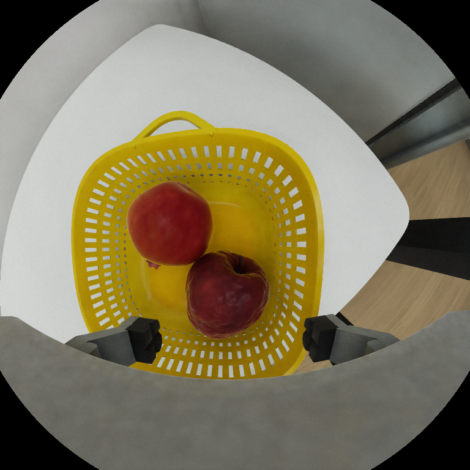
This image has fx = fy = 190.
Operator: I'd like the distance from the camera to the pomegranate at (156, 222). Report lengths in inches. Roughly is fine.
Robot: 5 in
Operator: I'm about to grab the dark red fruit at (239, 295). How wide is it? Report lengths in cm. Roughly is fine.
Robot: 6 cm
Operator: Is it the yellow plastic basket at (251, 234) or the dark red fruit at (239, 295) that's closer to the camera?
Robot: the dark red fruit
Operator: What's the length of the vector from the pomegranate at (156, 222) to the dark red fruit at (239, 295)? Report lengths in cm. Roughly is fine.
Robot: 7 cm
